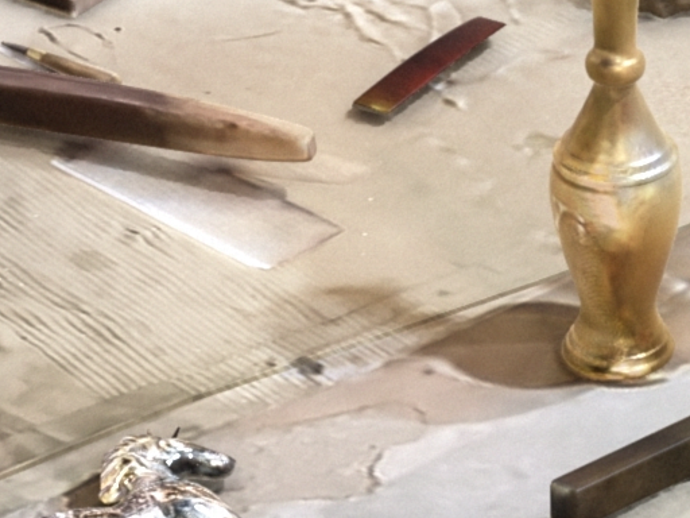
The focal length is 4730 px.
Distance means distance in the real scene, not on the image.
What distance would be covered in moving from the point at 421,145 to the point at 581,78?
5.52 inches

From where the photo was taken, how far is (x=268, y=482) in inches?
110.99

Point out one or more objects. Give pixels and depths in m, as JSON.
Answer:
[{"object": "brass vase", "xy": [617, 134], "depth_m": 2.828}]

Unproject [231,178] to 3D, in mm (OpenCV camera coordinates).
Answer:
(-75, -53, 3134)

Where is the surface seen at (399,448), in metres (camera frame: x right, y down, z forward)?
(0.033, 0.114, 2.846)

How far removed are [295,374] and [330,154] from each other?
27.3cm

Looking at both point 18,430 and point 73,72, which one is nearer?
point 18,430

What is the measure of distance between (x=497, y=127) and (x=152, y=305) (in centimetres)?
31.4

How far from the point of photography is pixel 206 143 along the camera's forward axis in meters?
3.111

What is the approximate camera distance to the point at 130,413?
113.56 inches

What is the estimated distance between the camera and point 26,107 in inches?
124.85

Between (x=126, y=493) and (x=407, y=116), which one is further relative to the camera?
(x=407, y=116)

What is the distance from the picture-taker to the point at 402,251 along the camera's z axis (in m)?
3.042

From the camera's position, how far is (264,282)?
3015 millimetres

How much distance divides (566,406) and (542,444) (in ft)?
0.148

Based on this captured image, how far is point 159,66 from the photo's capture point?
3275 mm

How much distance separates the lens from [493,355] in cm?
293.5
